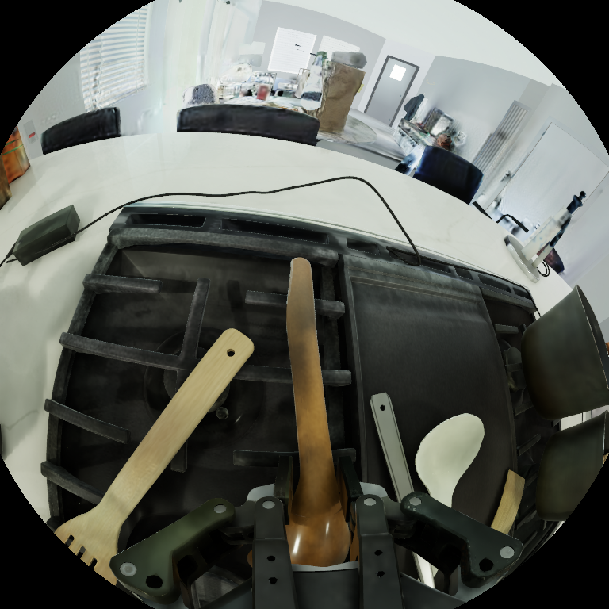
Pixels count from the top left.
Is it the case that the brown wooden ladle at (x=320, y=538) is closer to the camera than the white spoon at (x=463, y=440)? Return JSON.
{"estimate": true}
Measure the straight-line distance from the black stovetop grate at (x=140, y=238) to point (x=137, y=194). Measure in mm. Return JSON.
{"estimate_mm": 140}
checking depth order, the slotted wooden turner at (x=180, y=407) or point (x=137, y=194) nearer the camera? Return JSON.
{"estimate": "slotted wooden turner at (x=180, y=407)"}
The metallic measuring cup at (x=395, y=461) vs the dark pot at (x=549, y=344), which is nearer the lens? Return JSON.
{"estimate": "metallic measuring cup"}
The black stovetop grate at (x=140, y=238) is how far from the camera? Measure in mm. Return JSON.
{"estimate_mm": 190}
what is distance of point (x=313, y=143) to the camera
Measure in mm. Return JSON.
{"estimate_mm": 591}
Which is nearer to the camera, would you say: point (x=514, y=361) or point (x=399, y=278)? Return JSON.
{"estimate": "point (x=399, y=278)"}
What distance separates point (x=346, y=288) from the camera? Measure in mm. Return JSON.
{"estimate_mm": 217}
